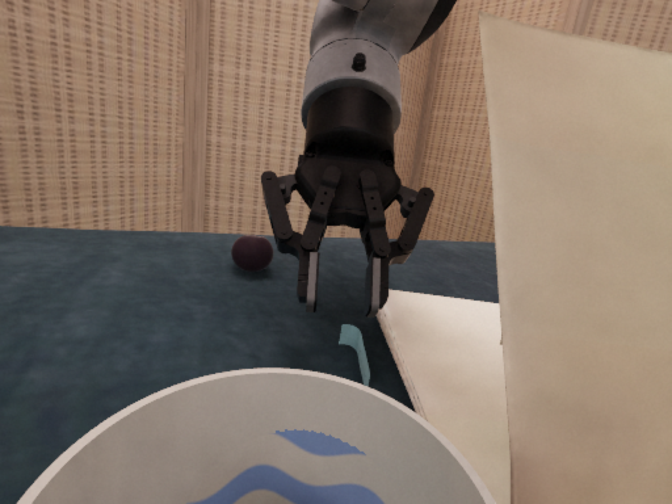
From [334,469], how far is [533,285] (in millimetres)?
119

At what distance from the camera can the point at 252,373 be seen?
0.102 metres

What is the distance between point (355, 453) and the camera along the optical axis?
0.105m

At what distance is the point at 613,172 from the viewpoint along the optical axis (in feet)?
0.649

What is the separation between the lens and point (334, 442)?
0.350 ft

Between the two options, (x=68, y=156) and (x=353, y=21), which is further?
(x=68, y=156)

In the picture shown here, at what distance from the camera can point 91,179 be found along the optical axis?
2.868 feet

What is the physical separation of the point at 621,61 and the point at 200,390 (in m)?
0.297

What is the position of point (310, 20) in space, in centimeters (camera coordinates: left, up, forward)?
(6.8, 61.7, 100.4)

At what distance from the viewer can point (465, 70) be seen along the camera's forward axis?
4.443 ft

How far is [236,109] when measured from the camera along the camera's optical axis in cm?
105.8

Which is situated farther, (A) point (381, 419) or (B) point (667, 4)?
(B) point (667, 4)

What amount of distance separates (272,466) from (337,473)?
0.019 meters

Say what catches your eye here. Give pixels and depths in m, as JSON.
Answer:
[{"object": "light blue bent strip", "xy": [348, 335], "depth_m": 0.308}]

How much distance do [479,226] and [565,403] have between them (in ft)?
4.176

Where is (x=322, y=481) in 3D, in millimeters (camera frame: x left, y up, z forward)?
(4, -67, 110)

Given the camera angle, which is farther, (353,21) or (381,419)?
(353,21)

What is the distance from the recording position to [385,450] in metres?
0.100
